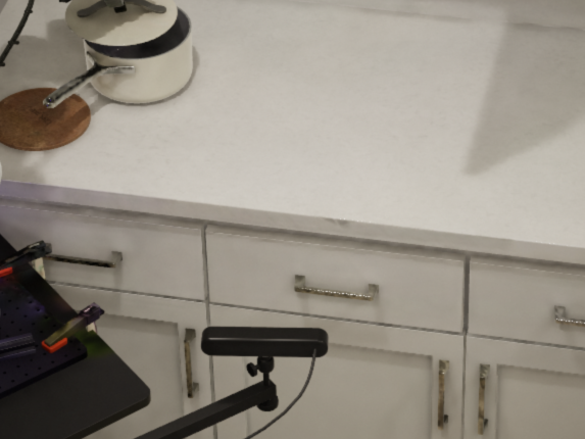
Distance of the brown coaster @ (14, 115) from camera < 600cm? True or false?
True.
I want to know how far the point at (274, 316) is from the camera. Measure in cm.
About 433cm.
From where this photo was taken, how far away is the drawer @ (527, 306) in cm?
About 419cm.
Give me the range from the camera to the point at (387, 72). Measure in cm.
About 447cm.
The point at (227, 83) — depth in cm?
About 446cm.
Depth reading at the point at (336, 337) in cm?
About 433cm.
